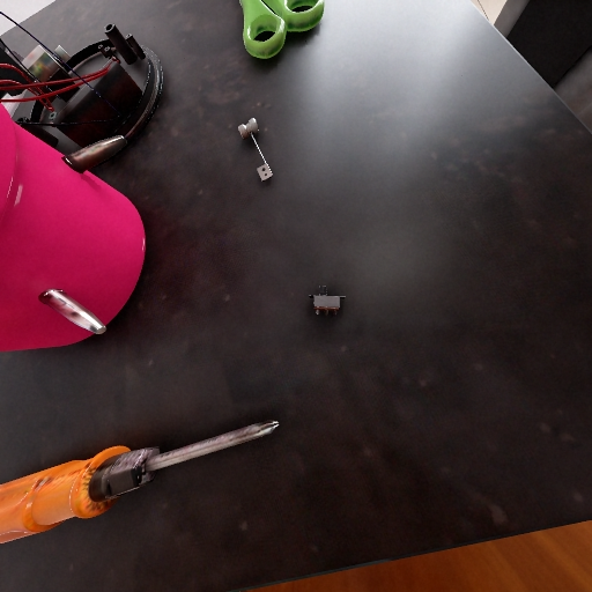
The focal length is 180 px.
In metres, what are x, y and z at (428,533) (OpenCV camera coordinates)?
(0.048, 0.086, 0.064)

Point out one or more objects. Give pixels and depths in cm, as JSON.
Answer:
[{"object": "orange screwdriver", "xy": [78, 496], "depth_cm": 6.7}, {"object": "green scissors", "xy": [306, 20], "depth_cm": 11.1}, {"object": "small slide switch", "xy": [327, 304], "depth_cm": 7.8}, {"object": "small silver cylinder", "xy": [252, 123], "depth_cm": 10.2}]

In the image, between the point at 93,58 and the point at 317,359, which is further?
the point at 93,58

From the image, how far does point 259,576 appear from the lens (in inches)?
2.78

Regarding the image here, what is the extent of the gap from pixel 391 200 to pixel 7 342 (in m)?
0.183

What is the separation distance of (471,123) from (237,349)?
0.160 metres

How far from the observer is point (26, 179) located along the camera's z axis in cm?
6.4

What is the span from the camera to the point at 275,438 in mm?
78

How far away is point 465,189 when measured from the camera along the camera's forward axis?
0.083 meters

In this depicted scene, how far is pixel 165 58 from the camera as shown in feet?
0.447

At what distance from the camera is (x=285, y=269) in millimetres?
91

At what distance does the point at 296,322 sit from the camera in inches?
3.35

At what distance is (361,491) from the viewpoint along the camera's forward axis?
0.070 meters

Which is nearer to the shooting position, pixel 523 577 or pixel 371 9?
pixel 371 9

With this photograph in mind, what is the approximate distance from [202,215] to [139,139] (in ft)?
0.285

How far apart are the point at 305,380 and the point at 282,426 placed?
2.2 centimetres

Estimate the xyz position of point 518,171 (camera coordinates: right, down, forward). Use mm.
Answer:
(100, -56, 80)

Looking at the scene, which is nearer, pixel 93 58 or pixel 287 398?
pixel 287 398
